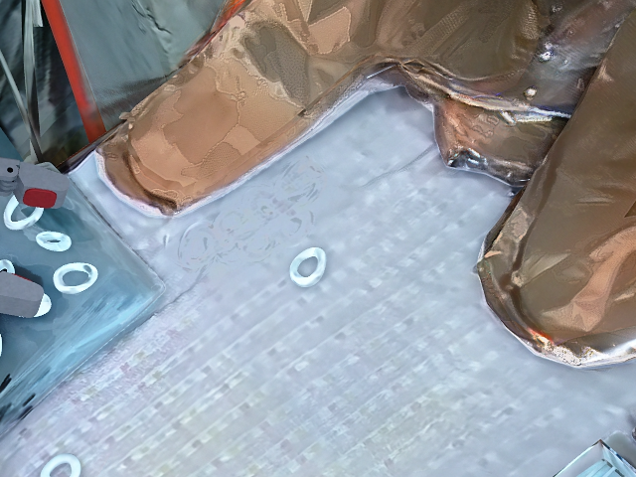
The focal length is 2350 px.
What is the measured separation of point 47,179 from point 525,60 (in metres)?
0.485

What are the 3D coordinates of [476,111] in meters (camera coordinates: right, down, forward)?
(0.156, -0.125, 2.314)

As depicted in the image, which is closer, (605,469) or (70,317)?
(605,469)

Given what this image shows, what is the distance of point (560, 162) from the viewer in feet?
7.414

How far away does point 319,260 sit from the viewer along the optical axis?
226.7cm

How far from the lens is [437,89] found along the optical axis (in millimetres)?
2355

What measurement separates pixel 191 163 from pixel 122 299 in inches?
6.98

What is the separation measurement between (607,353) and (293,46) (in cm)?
48.7

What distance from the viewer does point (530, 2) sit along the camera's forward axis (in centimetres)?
237.0

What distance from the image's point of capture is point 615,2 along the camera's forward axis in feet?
7.707

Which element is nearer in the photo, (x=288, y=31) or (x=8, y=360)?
(x=8, y=360)

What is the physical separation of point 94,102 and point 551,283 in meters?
0.792

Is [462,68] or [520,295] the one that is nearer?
[520,295]

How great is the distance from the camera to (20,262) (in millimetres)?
2284

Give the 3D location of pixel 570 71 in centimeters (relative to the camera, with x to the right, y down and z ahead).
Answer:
(25.0, -16.5, 232.1)

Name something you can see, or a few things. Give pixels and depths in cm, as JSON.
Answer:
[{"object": "white ring", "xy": [320, 251], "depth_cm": 227.4}]

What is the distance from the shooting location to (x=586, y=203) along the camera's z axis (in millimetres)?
2222

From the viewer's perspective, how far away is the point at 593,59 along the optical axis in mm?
2323
